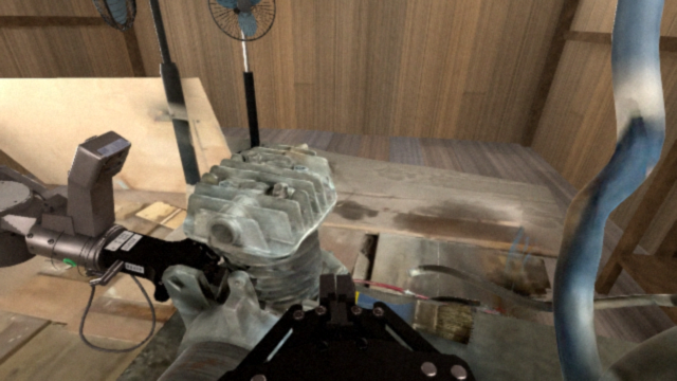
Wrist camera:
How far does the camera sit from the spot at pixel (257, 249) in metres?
0.214 m.
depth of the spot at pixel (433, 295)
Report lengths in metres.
1.407 m.
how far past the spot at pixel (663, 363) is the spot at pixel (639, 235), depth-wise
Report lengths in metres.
1.142 m.
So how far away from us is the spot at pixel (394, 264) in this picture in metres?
1.599 m.
